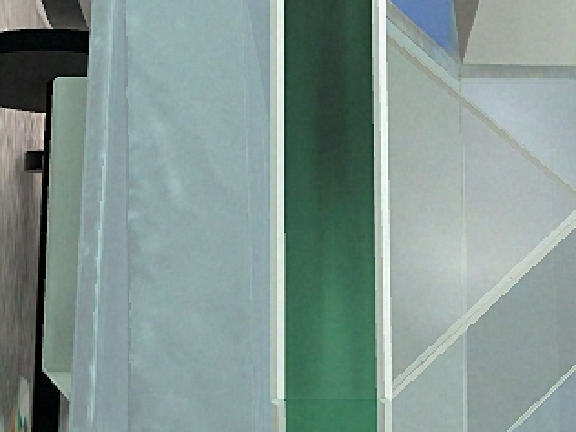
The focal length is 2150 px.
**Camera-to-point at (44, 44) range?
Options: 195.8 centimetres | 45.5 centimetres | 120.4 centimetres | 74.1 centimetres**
45.5 centimetres

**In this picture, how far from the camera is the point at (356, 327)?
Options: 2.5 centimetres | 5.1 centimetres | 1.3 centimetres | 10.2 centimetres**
10.2 centimetres

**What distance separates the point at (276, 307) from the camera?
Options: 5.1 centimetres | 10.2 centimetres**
10.2 centimetres

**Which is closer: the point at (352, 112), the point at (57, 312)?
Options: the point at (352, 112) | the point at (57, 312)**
the point at (352, 112)

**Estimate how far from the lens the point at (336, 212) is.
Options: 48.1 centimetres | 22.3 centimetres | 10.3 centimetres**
10.3 centimetres

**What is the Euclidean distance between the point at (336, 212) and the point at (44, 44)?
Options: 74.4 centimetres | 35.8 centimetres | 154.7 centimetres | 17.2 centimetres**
35.8 centimetres

